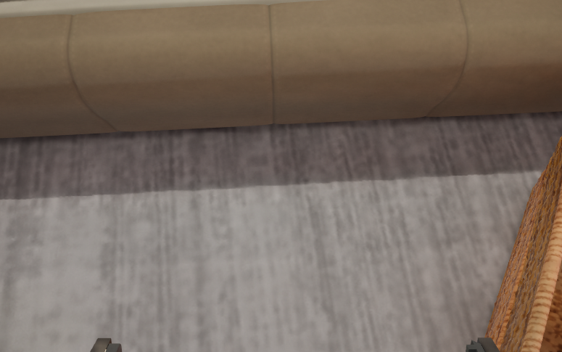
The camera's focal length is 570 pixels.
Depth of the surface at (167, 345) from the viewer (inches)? Around 28.7 inches
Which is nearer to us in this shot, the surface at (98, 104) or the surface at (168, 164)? The surface at (98, 104)
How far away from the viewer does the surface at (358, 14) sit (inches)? Around 25.6 inches
